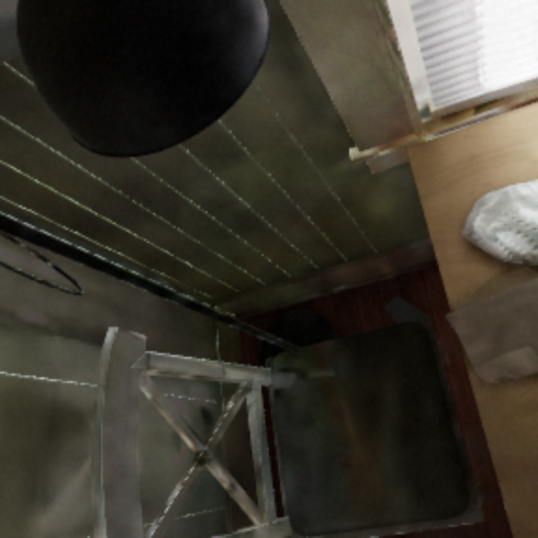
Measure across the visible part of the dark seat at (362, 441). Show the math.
Real size ≈ 39.0 cm
Edges: (336, 338), (384, 526)
Size in pixels = √((384 − 336)² + (526 − 338)²) = 194 px
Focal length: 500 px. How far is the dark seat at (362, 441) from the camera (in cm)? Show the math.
Depth = focal length × real size ÷ size in pixels = 500 × 39.0 ÷ 194 = 100.5 cm
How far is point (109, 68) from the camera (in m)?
0.385
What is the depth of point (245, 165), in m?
1.007
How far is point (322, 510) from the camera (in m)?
1.021
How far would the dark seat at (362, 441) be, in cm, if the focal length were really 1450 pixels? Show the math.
Depth = focal length × real size ÷ size in pixels = 1450 × 39.0 ÷ 194 = 291.5 cm
